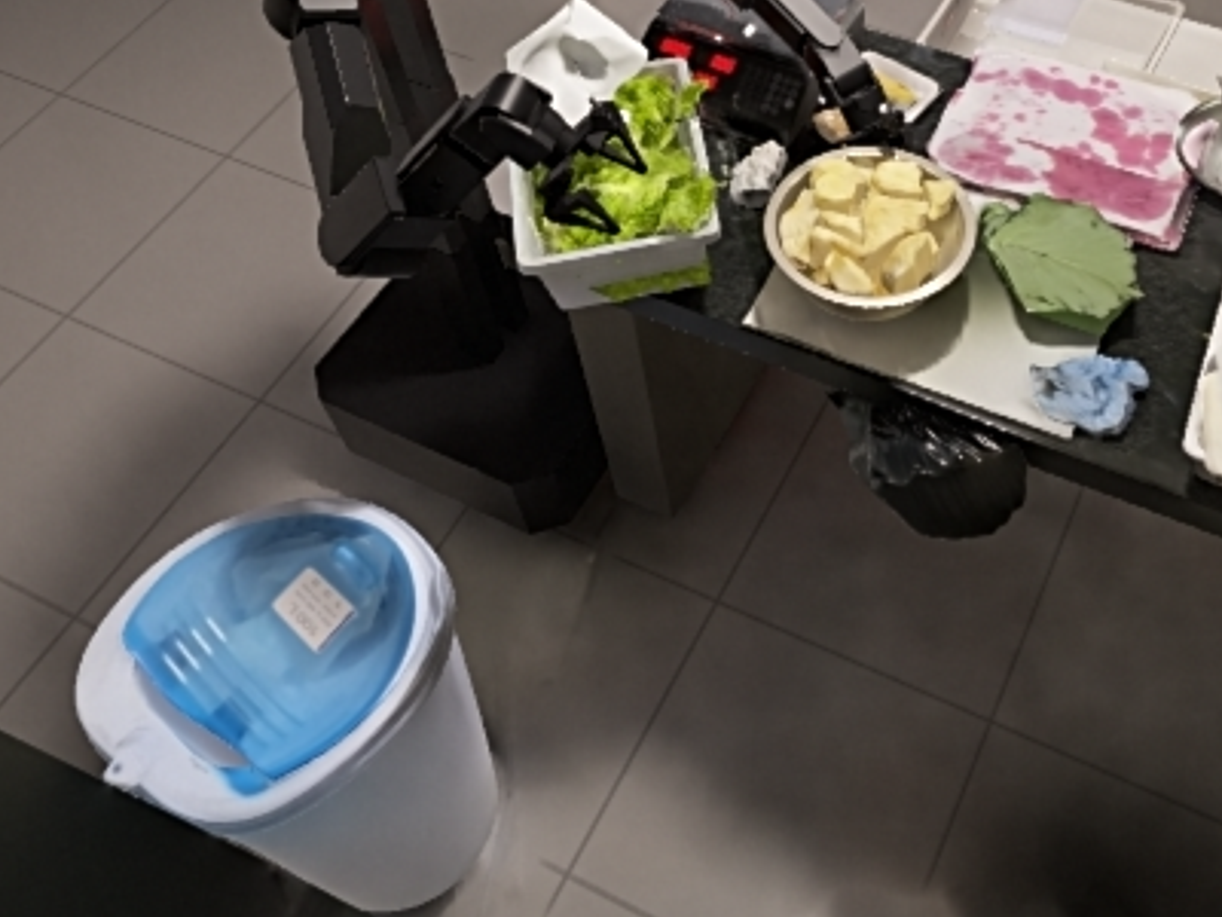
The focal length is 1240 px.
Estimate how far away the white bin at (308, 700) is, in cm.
166.0
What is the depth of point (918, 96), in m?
2.05
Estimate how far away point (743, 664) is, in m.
2.51
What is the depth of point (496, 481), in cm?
249.0
